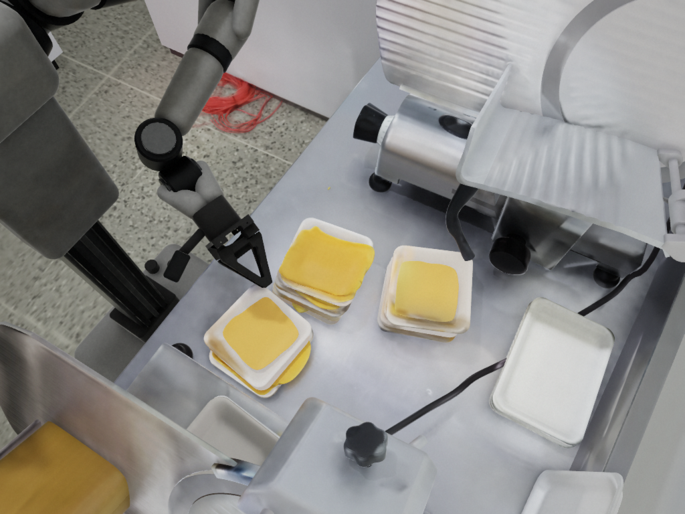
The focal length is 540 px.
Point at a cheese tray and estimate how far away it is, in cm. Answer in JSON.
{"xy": [445, 295], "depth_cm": 84.1}
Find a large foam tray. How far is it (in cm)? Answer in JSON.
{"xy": [553, 363], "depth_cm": 85.1}
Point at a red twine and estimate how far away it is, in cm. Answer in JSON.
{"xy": [244, 90], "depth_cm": 219.8}
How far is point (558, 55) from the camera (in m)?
0.800
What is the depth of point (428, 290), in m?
0.844
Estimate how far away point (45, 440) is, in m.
0.574
